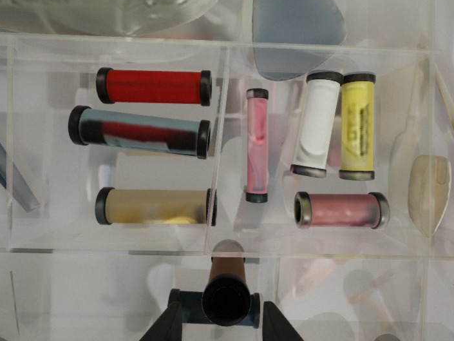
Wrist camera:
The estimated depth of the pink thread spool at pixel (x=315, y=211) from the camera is 5.7 inches.
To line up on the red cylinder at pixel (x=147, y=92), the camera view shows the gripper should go up.
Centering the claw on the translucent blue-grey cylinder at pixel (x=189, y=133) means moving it 0.6 inches to the left and 2.1 inches up.
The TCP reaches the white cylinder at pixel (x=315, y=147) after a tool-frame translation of 1.8 inches to the right, 1.8 inches up and 2.3 inches forward.
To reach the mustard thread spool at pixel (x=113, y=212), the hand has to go left.
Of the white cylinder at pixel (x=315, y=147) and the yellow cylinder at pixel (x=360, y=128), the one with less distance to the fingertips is the white cylinder.
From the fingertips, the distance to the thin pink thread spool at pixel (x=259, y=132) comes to 3.4 inches.
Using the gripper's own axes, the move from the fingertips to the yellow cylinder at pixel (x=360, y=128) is 2.7 inches to the right, 2.1 inches up and 2.4 inches forward.
